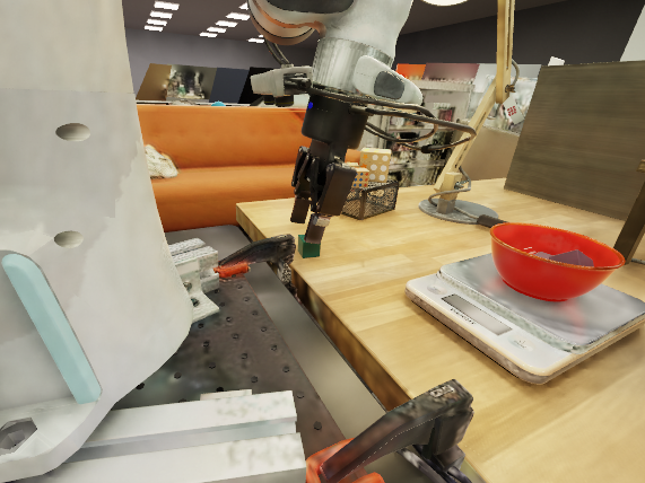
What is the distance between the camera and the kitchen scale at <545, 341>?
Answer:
29.6 cm or so.
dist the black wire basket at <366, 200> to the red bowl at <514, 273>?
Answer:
Looks like 29.4 cm.
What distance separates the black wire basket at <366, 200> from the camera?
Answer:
I'd estimate 58.8 cm.
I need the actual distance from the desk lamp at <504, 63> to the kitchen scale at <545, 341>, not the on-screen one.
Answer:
Just about 51.5 cm.
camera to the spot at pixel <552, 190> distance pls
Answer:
Depth: 80.6 cm.
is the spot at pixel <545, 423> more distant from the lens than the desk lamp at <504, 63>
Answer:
no
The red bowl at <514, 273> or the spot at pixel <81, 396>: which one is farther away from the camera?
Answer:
The farther one is the red bowl at <514, 273>.
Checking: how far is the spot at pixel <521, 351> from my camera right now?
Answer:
Close to 28.1 cm.
